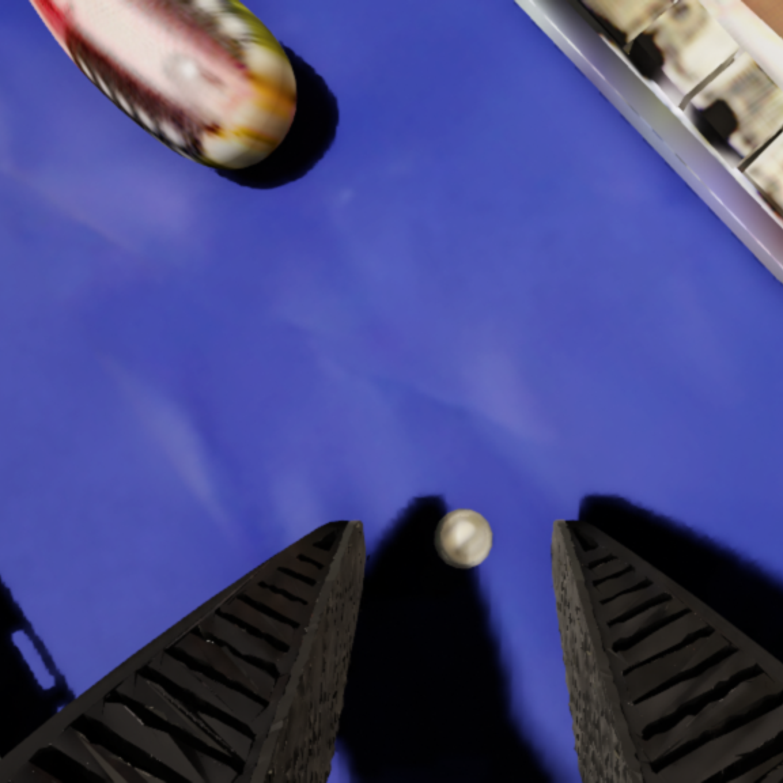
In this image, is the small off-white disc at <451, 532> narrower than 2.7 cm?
yes
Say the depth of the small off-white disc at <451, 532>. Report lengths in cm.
around 11.8 cm
